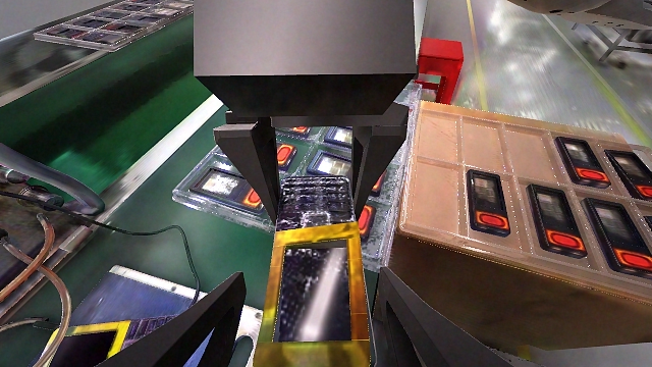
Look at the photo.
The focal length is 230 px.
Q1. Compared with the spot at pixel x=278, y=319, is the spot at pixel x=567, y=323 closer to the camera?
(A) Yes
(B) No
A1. B

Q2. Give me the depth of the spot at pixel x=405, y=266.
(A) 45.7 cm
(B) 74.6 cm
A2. A

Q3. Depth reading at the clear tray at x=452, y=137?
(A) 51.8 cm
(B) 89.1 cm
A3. A

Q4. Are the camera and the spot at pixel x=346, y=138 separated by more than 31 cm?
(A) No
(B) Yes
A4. B

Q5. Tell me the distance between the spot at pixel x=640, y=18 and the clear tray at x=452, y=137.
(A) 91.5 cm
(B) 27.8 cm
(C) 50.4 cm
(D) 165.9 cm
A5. B

